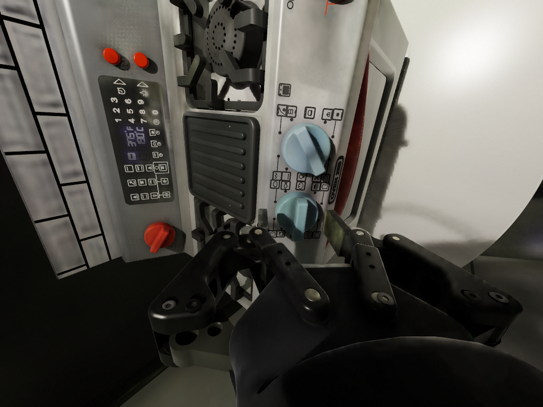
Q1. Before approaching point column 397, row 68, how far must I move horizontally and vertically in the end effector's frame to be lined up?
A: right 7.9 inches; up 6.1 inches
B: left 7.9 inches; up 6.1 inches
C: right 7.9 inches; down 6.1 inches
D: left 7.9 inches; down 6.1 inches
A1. A

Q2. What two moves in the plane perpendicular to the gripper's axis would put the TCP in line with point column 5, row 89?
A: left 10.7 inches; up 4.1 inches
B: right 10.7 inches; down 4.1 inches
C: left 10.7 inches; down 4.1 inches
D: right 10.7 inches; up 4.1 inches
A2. A

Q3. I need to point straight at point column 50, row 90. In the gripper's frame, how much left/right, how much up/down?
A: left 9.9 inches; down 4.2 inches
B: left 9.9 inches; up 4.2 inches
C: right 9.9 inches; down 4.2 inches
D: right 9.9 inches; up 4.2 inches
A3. B

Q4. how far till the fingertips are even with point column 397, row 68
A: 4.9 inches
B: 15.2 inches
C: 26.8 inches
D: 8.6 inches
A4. D

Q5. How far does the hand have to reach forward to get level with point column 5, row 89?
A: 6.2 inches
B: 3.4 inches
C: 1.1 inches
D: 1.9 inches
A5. B

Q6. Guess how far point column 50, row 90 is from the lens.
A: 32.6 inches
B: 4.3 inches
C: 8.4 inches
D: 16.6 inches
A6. C

